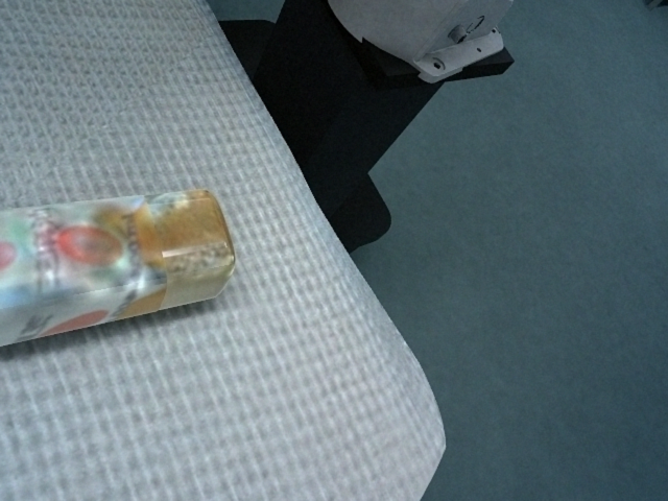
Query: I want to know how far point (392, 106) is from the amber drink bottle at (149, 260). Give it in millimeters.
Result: 392
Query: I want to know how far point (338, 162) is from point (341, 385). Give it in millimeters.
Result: 368
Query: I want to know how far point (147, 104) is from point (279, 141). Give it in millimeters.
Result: 101
